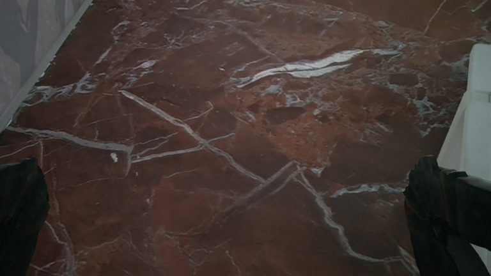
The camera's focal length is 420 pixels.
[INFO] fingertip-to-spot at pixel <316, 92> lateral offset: 0.057 m to the right
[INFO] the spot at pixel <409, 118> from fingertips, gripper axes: 0.115 m to the right / 0.061 m down / 0.165 m forward
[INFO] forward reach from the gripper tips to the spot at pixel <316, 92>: 0.194 m
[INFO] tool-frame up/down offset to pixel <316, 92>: 0.055 m down
